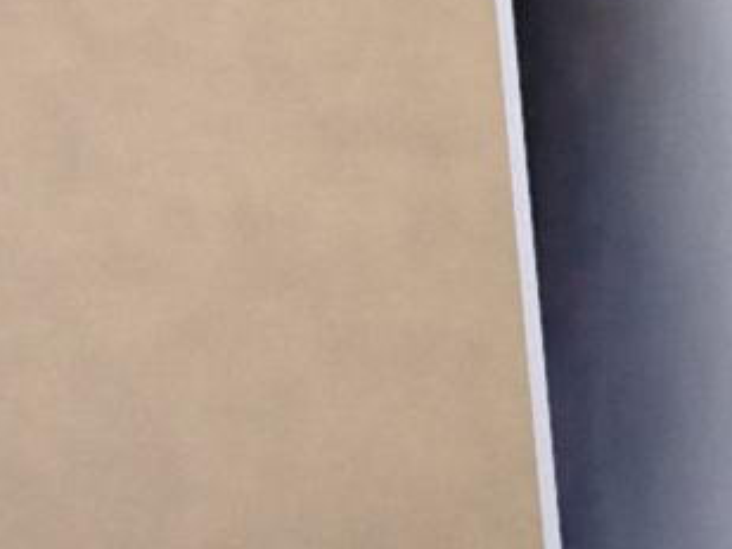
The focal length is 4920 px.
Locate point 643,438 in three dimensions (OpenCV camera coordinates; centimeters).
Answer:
(10.4, 6.2, 185.2)

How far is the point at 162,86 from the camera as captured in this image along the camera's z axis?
156.2cm

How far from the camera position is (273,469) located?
150.9 cm

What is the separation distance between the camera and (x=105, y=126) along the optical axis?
61.15 inches

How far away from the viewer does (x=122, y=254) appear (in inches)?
60.41

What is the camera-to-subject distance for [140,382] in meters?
1.52

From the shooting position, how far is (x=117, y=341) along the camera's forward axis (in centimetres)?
152.1

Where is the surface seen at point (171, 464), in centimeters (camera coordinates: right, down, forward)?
(-5.9, 5.8, 150.5)

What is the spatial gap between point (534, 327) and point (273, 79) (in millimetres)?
117

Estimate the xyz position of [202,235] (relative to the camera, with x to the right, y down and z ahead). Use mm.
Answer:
(-51, -12, 1541)

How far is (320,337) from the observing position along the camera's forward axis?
5.022 feet

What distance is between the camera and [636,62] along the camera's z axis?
186.1 cm

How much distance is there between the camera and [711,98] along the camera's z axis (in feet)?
5.67
